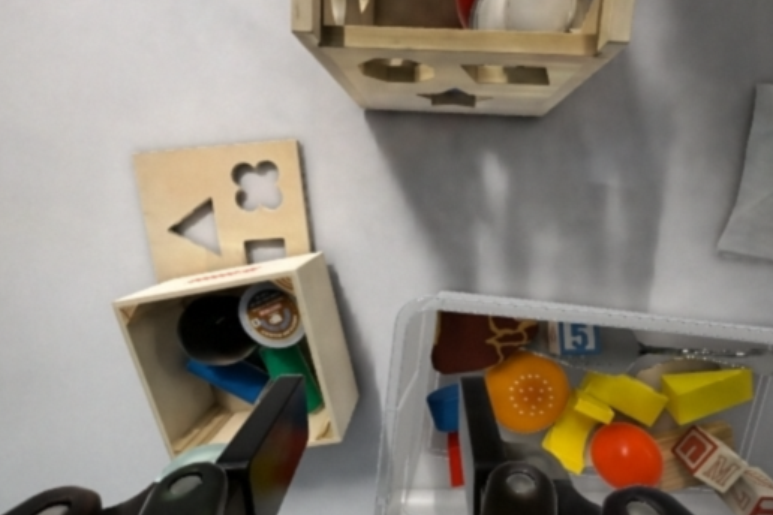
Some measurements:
> You're trying to reach point <598, 9>. Move left or right?
(a) left
(b) right
b
> Robot, how far are your fingertips from the yellow block at <604, 388>?
(a) 49.0 cm
(b) 13.6 cm
(c) 7.2 cm
(d) 25.8 cm
d
> How far left/right must the TCP travel to sit in line with the wooden lid at <167, 190>?
(a) 19.7 cm left
(b) 19.7 cm right
a
> does the tool need to go right to center on the block at <713, 454>
(a) Yes
(b) No
a
